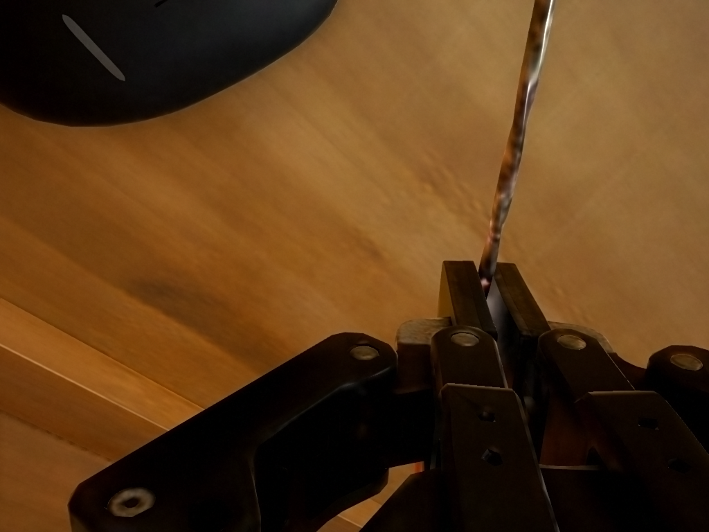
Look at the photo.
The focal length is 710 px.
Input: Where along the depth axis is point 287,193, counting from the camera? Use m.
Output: Maybe 0.236m.
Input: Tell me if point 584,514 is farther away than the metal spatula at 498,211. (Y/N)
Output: N
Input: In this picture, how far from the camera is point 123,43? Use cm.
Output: Maybe 16.3cm.
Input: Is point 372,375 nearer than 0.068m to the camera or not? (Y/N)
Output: N
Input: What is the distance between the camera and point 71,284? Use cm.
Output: Somewhere near 26.8cm.
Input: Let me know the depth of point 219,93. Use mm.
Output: Roughly 208mm from the viewpoint.
